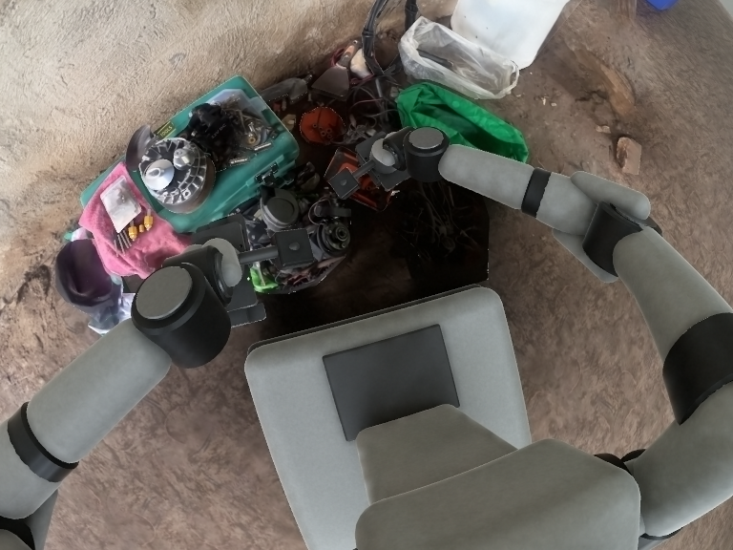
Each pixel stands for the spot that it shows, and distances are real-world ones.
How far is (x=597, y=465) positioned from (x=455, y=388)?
15.24 inches

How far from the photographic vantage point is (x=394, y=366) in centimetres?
56.7

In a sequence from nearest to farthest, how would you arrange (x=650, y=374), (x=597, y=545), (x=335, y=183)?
(x=597, y=545), (x=335, y=183), (x=650, y=374)

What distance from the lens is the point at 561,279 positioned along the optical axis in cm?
83.7

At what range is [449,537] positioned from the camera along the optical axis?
0.577 feet

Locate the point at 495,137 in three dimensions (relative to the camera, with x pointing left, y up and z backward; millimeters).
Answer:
(-307, 327, -781)

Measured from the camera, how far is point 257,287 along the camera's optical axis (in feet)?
2.322

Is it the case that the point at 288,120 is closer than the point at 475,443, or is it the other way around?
the point at 475,443

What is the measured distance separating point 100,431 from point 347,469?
441mm

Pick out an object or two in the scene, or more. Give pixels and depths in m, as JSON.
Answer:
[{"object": "dark purple container", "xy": [73, 280], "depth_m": 0.598}, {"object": "translucent plastic bag", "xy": [433, 43], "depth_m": 0.725}]

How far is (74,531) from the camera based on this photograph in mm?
618

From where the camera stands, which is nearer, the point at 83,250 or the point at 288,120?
the point at 83,250

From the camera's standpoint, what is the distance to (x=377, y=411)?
0.555 meters

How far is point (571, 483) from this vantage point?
184mm

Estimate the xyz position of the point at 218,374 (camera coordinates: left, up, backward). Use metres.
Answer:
(0.326, -0.219, -0.731)

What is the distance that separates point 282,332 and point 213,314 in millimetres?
529

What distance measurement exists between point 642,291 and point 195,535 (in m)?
1.016

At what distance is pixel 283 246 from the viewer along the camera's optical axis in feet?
1.298
